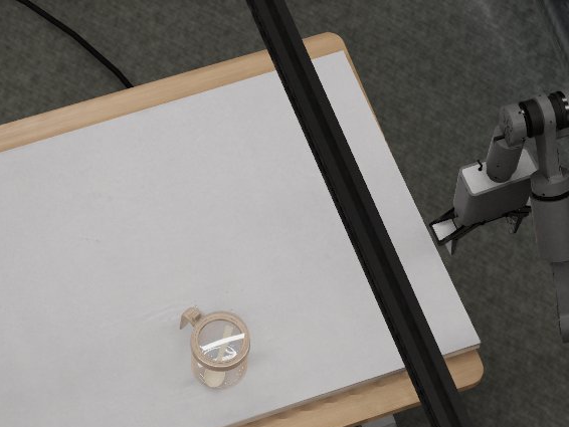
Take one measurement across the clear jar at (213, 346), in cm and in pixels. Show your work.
True size: about 8.5 cm
Opposite edges: (191, 353), (250, 335)
Size in the image = sqrt((250 - 191)^2 + (353 - 335)^2) = 62 px
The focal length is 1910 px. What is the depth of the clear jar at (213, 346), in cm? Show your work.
Distance from the camera = focal length * true size / size in the image = 1910 * 8.5 / 62 = 261.9 cm
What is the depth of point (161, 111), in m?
2.830
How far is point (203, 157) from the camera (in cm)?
280.2
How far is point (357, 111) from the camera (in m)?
2.852
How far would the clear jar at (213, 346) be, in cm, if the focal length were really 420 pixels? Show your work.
Distance from the camera = focal length * true size / size in the image = 420 * 8.5 / 62 = 57.6 cm
